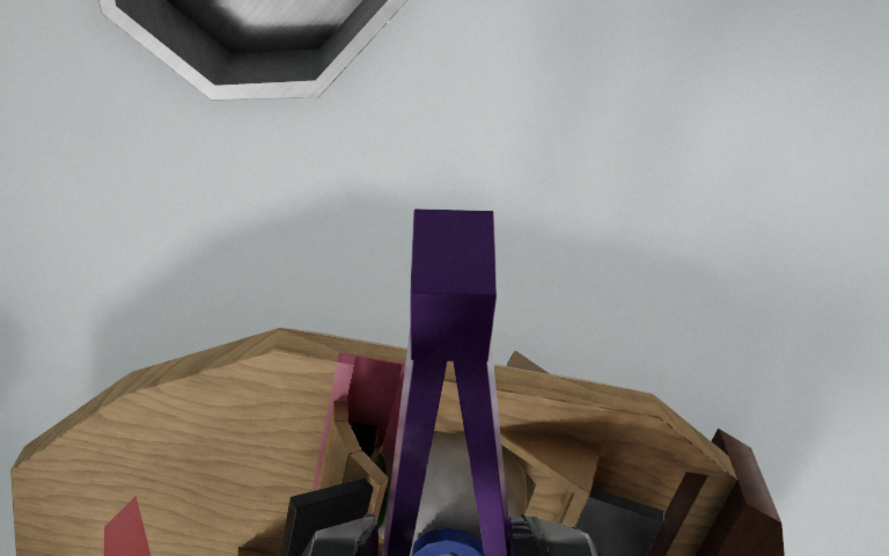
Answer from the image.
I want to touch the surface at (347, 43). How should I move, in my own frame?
left by 21 millimetres, up by 88 millimetres, forward by 47 millimetres
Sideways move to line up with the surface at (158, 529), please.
left by 78 millimetres
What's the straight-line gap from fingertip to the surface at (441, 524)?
roughly 50 millimetres
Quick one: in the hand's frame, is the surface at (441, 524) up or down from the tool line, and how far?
down by 24 millimetres
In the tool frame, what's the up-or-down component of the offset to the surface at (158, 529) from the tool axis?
down by 39 millimetres
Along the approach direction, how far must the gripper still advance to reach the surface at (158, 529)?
roughly 67 millimetres
